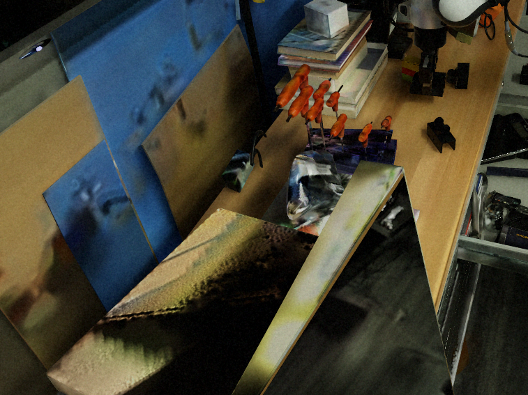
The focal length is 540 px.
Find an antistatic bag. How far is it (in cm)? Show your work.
Position in the image: (313, 183)
Edges: (300, 152), (318, 209)
Span in the image = √((318 − 300)² + (209 − 152)²) = 60 px
True span ≈ 11.0 cm
Distance from the camera = focal length × true span ÷ span in the image = 540 × 11.0 ÷ 60 = 99.0 cm
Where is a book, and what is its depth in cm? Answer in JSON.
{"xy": [310, 42], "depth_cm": 132.4}
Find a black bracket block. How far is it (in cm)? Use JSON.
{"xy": [436, 86], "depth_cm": 129.5}
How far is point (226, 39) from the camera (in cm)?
157.3
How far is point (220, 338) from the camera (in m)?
0.67
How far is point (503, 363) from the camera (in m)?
1.77
